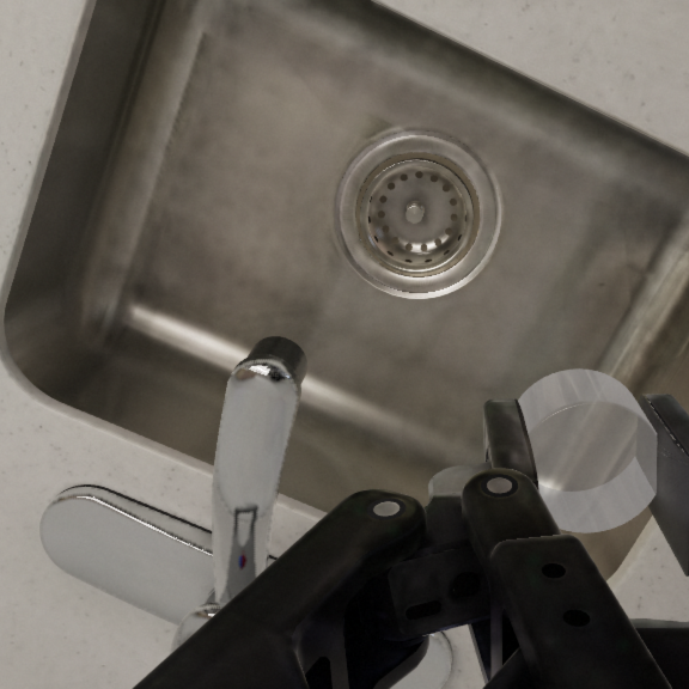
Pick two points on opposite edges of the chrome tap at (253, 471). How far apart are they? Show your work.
Physical span ≈ 2.5 cm
Edges: (214, 463), (281, 477)
Apparent span = √((281 - 214)² + (477 - 463)²) = 68 px
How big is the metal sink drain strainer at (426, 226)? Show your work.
Physical span ≈ 7.9 cm
Edges: (376, 175), (456, 256)
Apparent span = √((456 - 376)² + (256 - 175)²) = 114 px
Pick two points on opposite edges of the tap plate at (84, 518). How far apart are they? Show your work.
Physical span ≈ 5.8 cm
Edges: (109, 594), (148, 505)
Apparent span = √((148 - 109)² + (594 - 505)²) = 97 px
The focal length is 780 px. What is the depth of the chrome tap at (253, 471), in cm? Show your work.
Distance from the camera = focal length · physical span / apparent span = 780 · 2.5 / 68 = 28.7 cm
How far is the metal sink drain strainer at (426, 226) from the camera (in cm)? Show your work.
Distance from the camera = focal length · physical span / apparent span = 780 · 7.9 / 114 = 54.1 cm
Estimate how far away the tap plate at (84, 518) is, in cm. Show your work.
Distance from the camera = focal length · physical span / apparent span = 780 · 5.8 / 97 = 46.6 cm
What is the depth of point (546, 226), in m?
0.539
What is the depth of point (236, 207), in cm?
54.1
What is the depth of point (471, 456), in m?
0.590
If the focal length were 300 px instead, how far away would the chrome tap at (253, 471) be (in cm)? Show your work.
Distance from the camera = focal length · physical span / apparent span = 300 · 2.5 / 68 = 11.0 cm
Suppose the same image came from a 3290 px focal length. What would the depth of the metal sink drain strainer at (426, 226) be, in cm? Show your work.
Distance from the camera = focal length · physical span / apparent span = 3290 · 7.9 / 114 = 228.0 cm
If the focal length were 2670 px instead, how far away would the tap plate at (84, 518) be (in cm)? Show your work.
Distance from the camera = focal length · physical span / apparent span = 2670 · 5.8 / 97 = 159.6 cm
